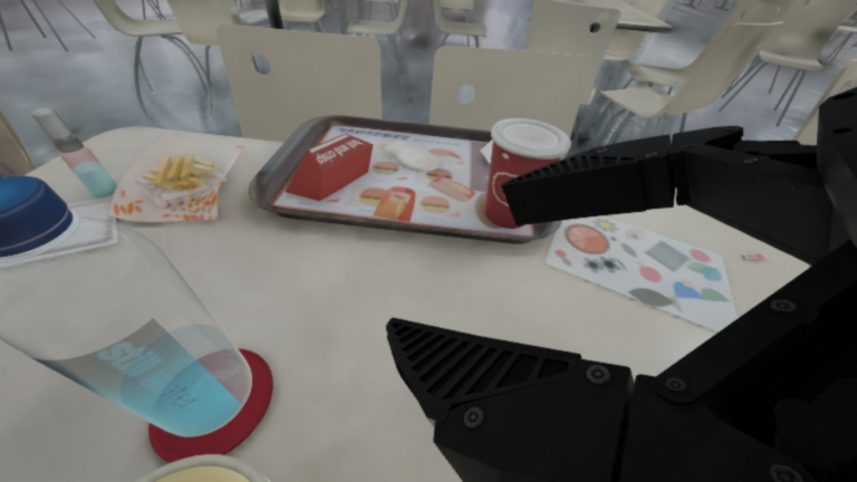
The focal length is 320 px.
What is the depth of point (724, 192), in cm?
11.2
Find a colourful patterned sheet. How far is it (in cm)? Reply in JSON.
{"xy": [643, 259], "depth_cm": 41.6}
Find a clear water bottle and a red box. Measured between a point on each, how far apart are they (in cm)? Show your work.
Clear water bottle: pixel (98, 278), depth ≈ 13.7 cm
Red box: pixel (333, 175), depth ≈ 45.4 cm
Offset across the image ≈ 11.0 cm
Depth offset = 45.4 - 13.7 = 31.7 cm
Straight-line distance = √(offset across the image² + depth offset²) = √(11.0² + 31.7²) = 33.6 cm
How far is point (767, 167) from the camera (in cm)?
9.5
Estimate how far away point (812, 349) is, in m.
0.062
